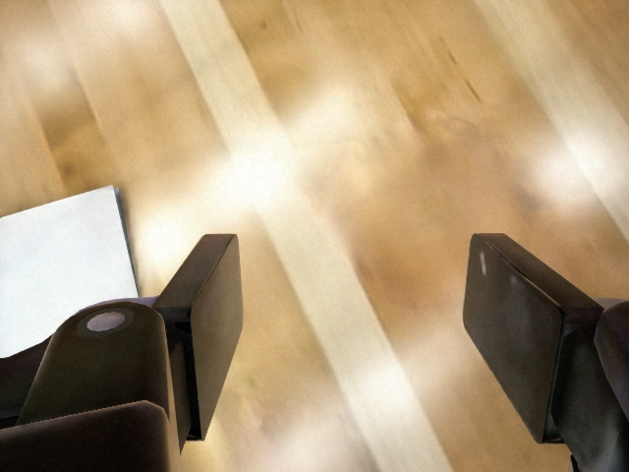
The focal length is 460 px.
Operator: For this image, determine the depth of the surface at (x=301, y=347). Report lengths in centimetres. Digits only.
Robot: 19.2
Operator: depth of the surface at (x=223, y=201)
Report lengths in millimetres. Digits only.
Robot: 206
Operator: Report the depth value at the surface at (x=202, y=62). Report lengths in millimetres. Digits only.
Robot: 218
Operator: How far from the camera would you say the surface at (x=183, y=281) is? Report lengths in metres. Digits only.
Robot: 0.069
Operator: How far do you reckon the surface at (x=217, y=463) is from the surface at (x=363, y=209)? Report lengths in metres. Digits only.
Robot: 0.122
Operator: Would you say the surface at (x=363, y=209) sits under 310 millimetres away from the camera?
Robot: yes
